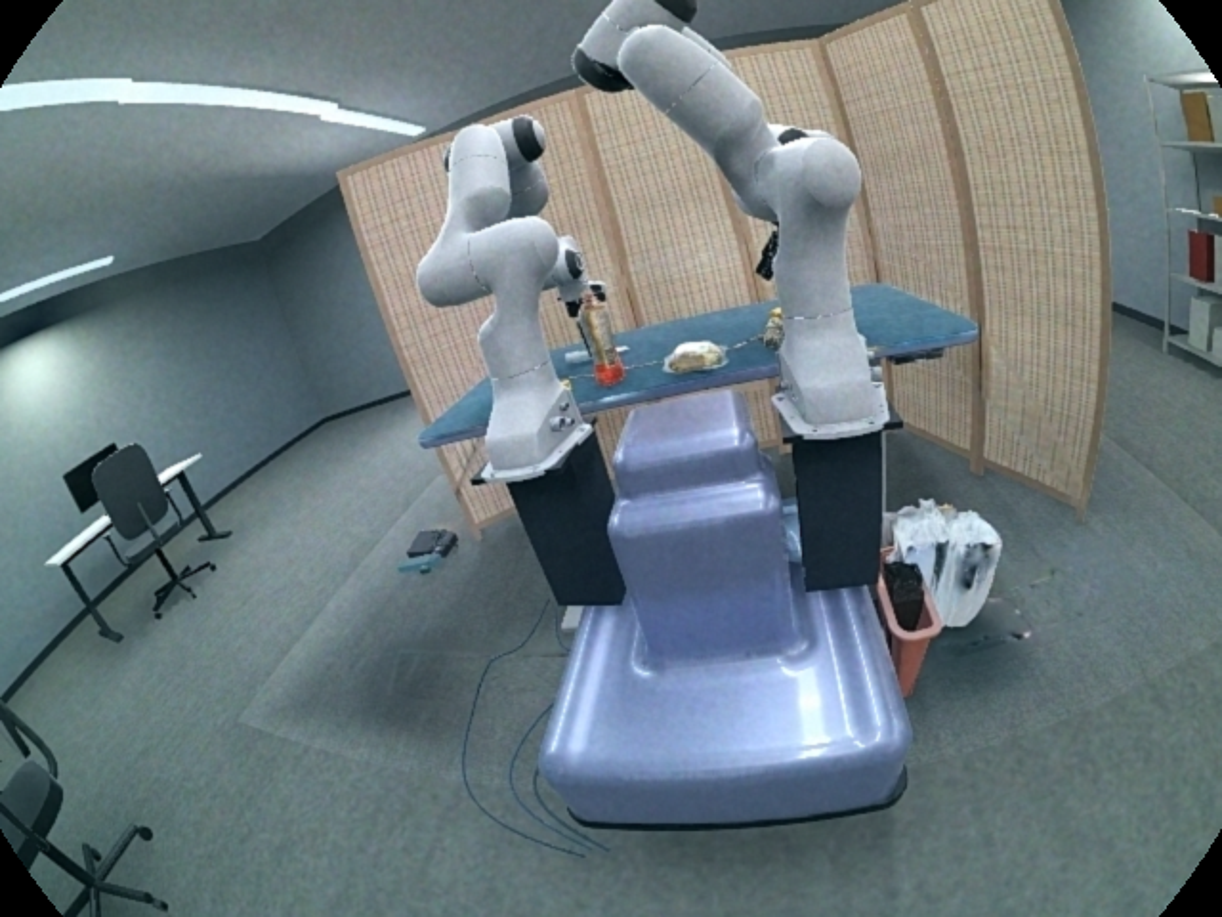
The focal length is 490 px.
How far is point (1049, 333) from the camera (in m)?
1.035
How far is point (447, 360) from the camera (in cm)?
189.0
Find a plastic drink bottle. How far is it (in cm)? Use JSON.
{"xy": [600, 335], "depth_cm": 105.5}
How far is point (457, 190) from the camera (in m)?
0.722
